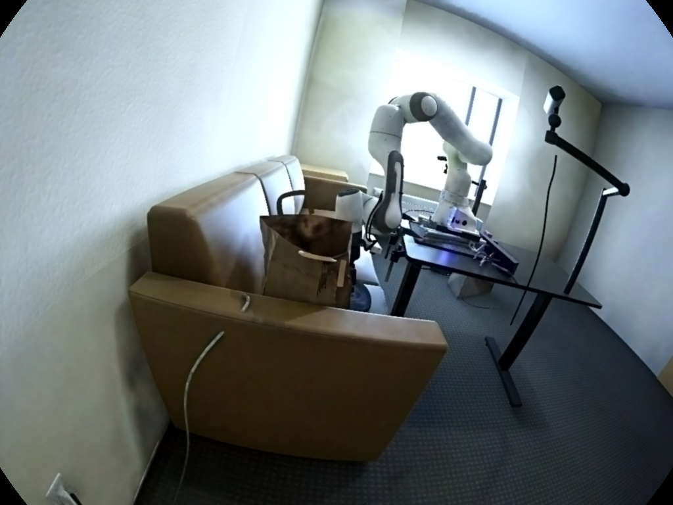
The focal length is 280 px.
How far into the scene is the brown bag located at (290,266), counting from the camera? 58.5 cm
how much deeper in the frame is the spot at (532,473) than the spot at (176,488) 17.3 cm
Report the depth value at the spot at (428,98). 74.2 cm
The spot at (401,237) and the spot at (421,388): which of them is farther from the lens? the spot at (401,237)
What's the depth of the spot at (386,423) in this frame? 67.8 cm
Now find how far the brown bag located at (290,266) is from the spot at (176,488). 87.9 cm
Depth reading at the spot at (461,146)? 92.1 cm
